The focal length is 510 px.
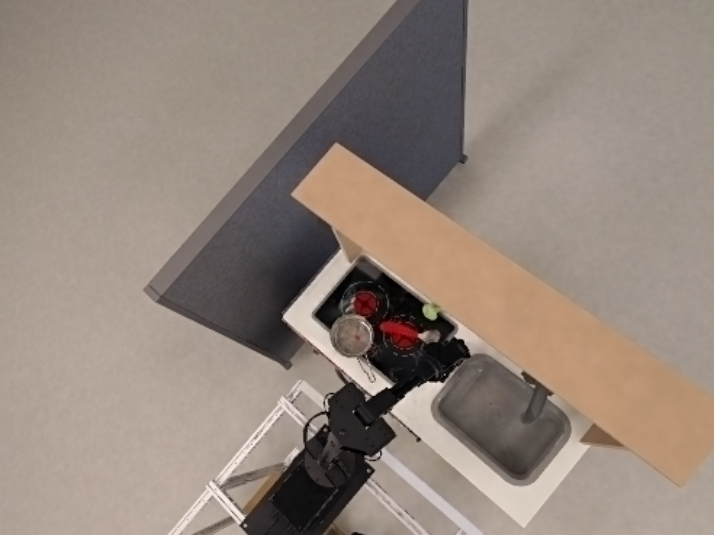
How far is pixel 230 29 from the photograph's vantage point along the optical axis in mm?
2339

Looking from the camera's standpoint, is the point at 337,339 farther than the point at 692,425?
Yes

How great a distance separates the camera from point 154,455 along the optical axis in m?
1.821

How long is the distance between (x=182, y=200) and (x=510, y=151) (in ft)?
4.333

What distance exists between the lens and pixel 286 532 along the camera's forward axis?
99.8cm

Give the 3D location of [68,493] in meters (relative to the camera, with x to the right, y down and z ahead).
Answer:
(-1.100, 0.865, 1.815)

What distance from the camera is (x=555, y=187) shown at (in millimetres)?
1939

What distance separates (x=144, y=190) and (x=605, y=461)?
1994 millimetres

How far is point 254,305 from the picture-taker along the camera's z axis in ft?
4.536

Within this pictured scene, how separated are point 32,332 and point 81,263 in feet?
1.178

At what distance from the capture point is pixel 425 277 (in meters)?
0.755

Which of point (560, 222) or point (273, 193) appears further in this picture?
point (560, 222)

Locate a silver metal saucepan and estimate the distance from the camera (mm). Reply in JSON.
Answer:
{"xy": [349, 348], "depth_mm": 1166}

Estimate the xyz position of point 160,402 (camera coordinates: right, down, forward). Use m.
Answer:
(-0.757, 0.519, 1.877)

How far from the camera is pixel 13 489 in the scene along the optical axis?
6.047 ft

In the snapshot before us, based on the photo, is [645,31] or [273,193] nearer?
[273,193]

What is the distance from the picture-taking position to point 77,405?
191.1 cm

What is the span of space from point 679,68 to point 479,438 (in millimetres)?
1644
